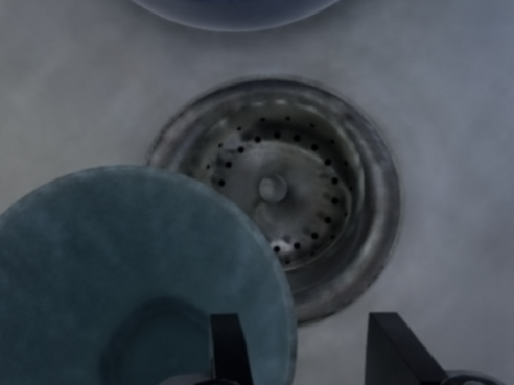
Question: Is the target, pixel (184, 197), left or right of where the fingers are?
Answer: left

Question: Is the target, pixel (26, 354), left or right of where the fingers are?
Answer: left

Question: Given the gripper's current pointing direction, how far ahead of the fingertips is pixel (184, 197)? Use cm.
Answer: It's 3.2 centimetres.

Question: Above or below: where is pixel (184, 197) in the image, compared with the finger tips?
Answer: In the image, pixel (184, 197) is above the finger tips.

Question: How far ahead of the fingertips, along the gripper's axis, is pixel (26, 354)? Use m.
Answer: Around 0.049 metres to go.

